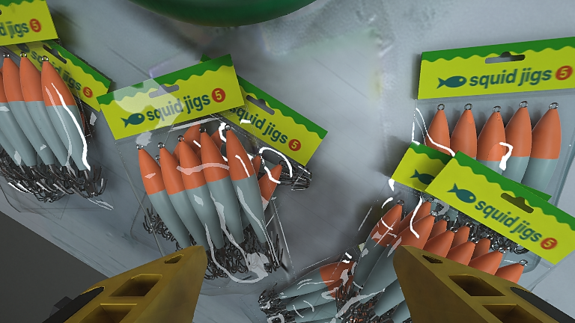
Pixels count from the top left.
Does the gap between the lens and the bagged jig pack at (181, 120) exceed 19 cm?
No.
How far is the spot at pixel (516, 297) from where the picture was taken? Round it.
The distance from the camera to the spot at pixel (516, 297) comes out to 6 cm.
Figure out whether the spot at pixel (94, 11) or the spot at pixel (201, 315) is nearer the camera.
Out of the spot at pixel (201, 315) and the spot at pixel (94, 11), closest to the camera is the spot at pixel (94, 11).
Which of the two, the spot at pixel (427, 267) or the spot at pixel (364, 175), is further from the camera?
Between the spot at pixel (364, 175) and the spot at pixel (427, 267), the one that lies farther from the camera is the spot at pixel (364, 175).
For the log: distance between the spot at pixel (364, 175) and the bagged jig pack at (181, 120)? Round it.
The spot at pixel (364, 175) and the bagged jig pack at (181, 120) sit about 14 cm from each other.
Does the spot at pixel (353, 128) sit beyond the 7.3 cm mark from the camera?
Yes.
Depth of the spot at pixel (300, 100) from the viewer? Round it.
From where the picture was taken, the spot at pixel (300, 100) is about 15 cm away.
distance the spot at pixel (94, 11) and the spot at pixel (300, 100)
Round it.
The straight-line distance between the spot at pixel (94, 11) and the spot at pixel (300, 100) is 17 cm.
